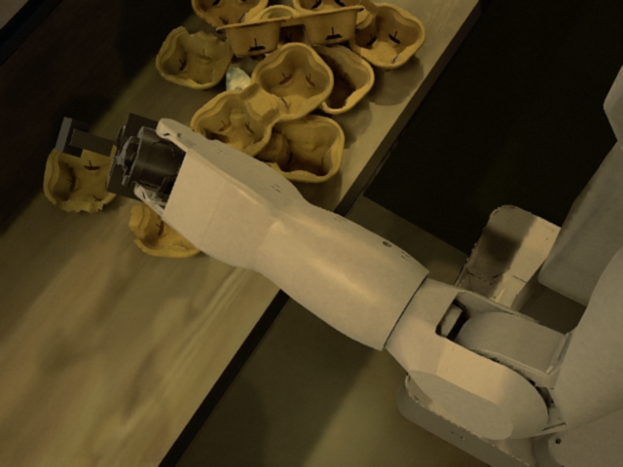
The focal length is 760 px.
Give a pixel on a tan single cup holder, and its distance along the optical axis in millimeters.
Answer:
(187, 66), 1194 millimeters

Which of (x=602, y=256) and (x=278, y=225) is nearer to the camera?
(x=278, y=225)

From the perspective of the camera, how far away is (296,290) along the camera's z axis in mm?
770

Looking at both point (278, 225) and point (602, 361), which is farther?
point (278, 225)

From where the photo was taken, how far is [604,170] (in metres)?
1.04

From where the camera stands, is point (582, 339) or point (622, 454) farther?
point (622, 454)

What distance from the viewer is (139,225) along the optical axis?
104.6 cm

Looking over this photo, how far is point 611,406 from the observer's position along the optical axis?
646 mm

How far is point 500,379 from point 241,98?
23.06 inches

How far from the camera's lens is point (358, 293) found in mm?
738

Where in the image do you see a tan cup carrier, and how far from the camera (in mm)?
(295, 65), 1126 mm

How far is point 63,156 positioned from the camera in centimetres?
110.2

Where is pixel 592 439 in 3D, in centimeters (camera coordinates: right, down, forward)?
(50.2, 36.8, 136.4)

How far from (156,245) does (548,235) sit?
942 mm

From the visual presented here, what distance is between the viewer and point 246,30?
108.6 centimetres

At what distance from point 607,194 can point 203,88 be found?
23.06 inches

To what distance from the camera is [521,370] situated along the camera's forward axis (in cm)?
69.8

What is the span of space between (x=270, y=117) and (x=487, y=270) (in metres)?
0.74

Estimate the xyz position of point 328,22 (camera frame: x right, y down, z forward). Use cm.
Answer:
(2.4, -30.3, 109.8)
